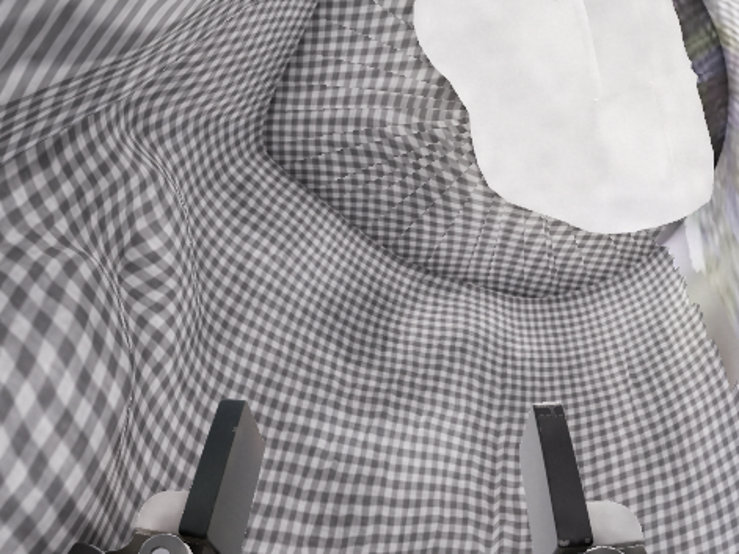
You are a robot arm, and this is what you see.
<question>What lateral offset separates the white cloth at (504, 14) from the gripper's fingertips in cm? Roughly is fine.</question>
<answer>Right by 5 centimetres</answer>
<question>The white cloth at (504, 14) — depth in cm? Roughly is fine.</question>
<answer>19 centimetres</answer>
